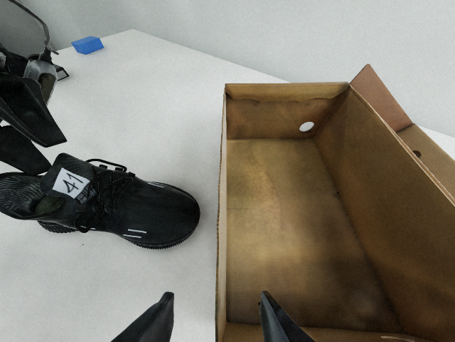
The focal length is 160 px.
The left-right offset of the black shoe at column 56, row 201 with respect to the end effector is 0.264 metres to the left.
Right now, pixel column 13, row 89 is 0.283 metres from the gripper tips.
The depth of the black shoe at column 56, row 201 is 0.253 metres.
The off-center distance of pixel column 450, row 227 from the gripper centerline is 0.207 metres to the right.
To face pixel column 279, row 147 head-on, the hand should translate 0.121 metres to the right and 0.143 metres up.
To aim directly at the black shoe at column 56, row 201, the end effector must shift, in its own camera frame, up.
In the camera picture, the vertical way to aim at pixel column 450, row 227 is up.
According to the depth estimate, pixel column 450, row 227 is 0.144 metres from the camera.
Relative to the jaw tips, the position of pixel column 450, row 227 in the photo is higher.
